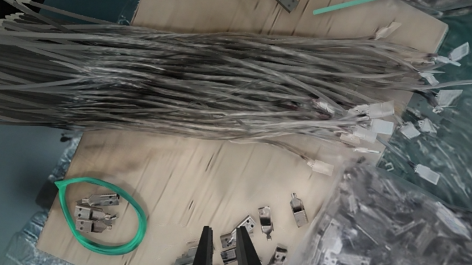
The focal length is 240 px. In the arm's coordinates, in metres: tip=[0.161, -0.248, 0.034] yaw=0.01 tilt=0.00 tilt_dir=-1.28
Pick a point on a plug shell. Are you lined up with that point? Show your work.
Plug shell: at (264, 212)
Where the gripper would land: (222, 212)
Gap right in the image ≈ 0.043 m
Gap up in the image ≈ 0.002 m
Image right, in the arm's axes = (cos(yaw), sin(yaw)) = (cos(0.01), sin(0.01)) = (1.000, 0.010)
Image up, in the arm's axes = (-sin(yaw), cos(yaw)) = (-0.010, 1.000)
Move = gap right · image right + gap up · image up = 0.043 · (1.000, 0.010) + 0.002 · (-0.010, 1.000) = (0.043, 0.002) m
Target = tip + move = (0.161, -0.248) + (0.043, 0.002) = (0.204, -0.246) m
Length of the move = √(0.043² + 0.002²) = 0.043 m
Lined up (within 0.02 m)? 0.043 ≥ 0.02, so no
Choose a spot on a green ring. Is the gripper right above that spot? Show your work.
Green ring: at (141, 230)
Where the gripper would land: (222, 212)
Gap right in the image ≈ -0.084 m
Gap up in the image ≈ -0.017 m
Image right, in the arm's axes = (cos(yaw), sin(yaw)) = (cos(0.01), sin(0.01)) = (1.000, 0.010)
Image up, in the arm's axes = (-sin(yaw), cos(yaw)) = (-0.010, 1.000)
Move = gap right · image right + gap up · image up = -0.084 · (1.000, 0.010) + (-0.017) · (-0.010, 1.000) = (-0.084, -0.018) m
Target = tip + move = (0.161, -0.248) + (-0.084, -0.018) = (0.077, -0.266) m
Length of the move = √((-0.084)² + (-0.018)²) = 0.086 m
Lined up (within 0.02 m)? 0.086 ≥ 0.02, so no
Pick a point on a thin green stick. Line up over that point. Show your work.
Thin green stick: at (318, 11)
Where the gripper would land: (222, 212)
Gap right in the image ≈ 0.093 m
Gap up in the image ≈ 0.205 m
Image right, in the arm's axes = (cos(yaw), sin(yaw)) = (cos(0.01), sin(0.01)) = (1.000, 0.010)
Image up, in the arm's axes = (-sin(yaw), cos(yaw)) = (-0.010, 1.000)
Move = gap right · image right + gap up · image up = 0.093 · (1.000, 0.010) + 0.205 · (-0.010, 1.000) = (0.091, 0.206) m
Target = tip + move = (0.161, -0.248) + (0.091, 0.206) = (0.252, -0.042) m
Length of the move = √(0.091² + 0.206²) = 0.225 m
Lined up before the move (within 0.02 m)? 0.225 ≥ 0.02, so no
